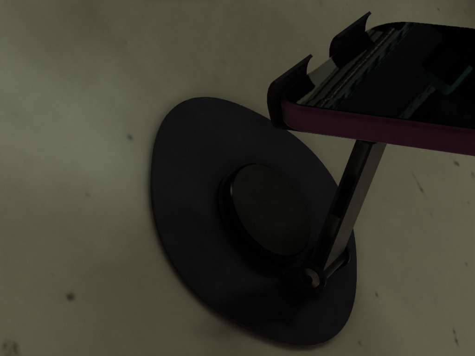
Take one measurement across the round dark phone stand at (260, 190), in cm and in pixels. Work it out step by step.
Physical span ≈ 6.5 cm
Edges: (151, 168), (359, 211)
Span in the image = √((359 - 151)² + (211 - 168)²) = 212 px
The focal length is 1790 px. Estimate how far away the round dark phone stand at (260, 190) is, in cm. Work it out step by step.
Distance from the camera = focal length · physical span / span in the image = 1790 · 6.5 / 212 = 54.9 cm
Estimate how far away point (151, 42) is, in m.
0.57
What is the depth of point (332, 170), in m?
0.60
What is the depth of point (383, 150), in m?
0.54
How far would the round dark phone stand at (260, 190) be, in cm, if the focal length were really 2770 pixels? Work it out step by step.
Distance from the camera = focal length · physical span / span in the image = 2770 · 6.5 / 212 = 84.9 cm
